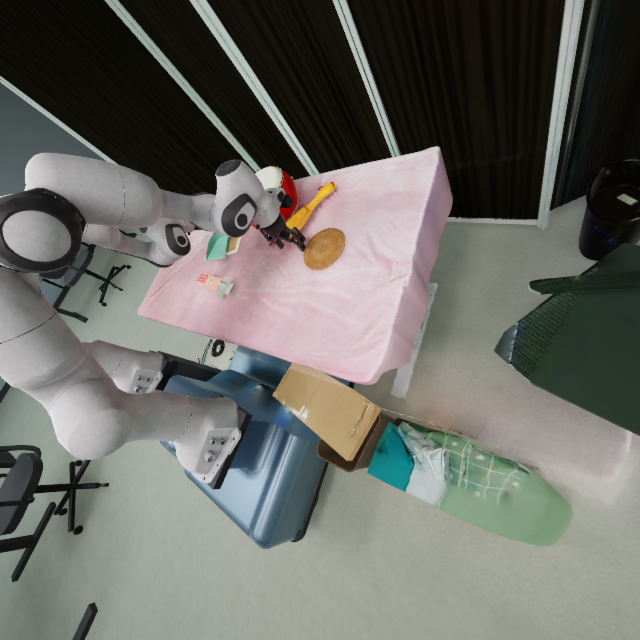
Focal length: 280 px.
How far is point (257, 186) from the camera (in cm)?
71.3
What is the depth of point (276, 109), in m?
1.360
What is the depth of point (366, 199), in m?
0.875
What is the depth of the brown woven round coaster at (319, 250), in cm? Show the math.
True size ~ 15.3 cm
Opposite edges: (307, 266), (341, 231)
Apparent size = sqrt((341 - 307)**2 + (266 - 231)**2) = 49 px
Depth = focal length * true size / apparent size = 280 * 15.3 / 49 = 87.4 cm
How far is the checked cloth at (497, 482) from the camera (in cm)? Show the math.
True size ~ 20.5 cm
Opposite edges: (477, 526), (508, 459)
Apparent size = sqrt((508 - 477)**2 + (526 - 459)**2) = 74 px
Depth = focal length * true size / apparent size = 280 * 20.5 / 74 = 77.6 cm
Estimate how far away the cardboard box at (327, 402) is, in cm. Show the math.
True size ~ 19.6 cm
Opposite edges: (310, 428), (341, 383)
Apparent size = sqrt((341 - 310)**2 + (428 - 383)**2) = 55 px
Depth = focal length * true size / apparent size = 280 * 19.6 / 55 = 99.8 cm
